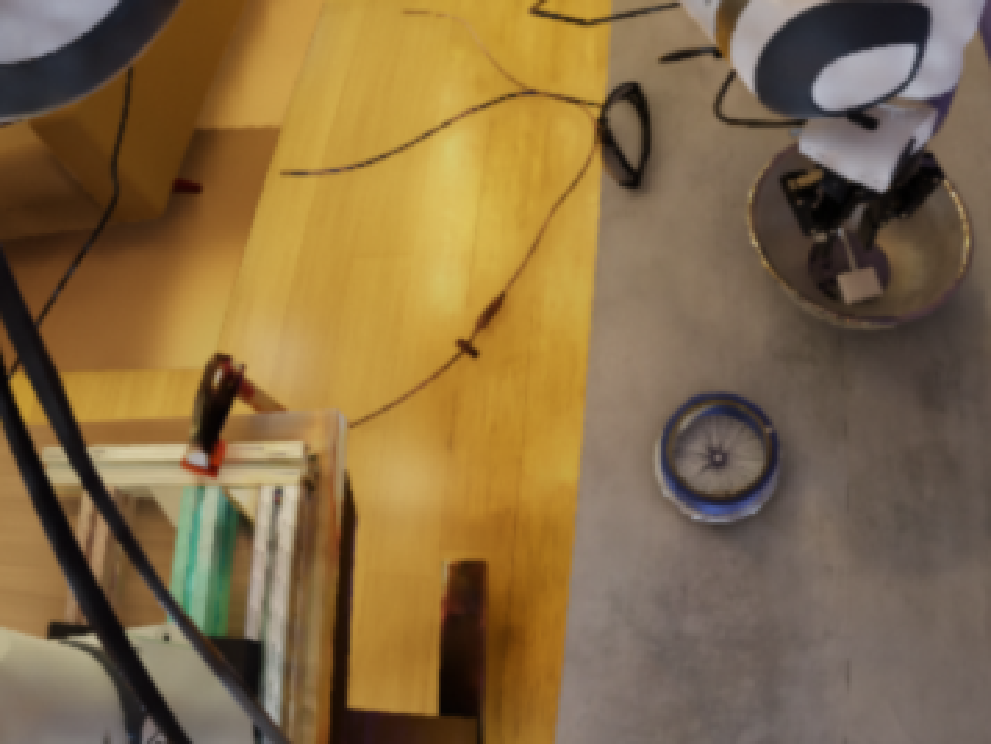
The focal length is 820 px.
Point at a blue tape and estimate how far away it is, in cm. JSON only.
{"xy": [748, 417], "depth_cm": 64.0}
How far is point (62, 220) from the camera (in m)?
1.802
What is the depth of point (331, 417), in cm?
70.1
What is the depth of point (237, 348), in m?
1.709
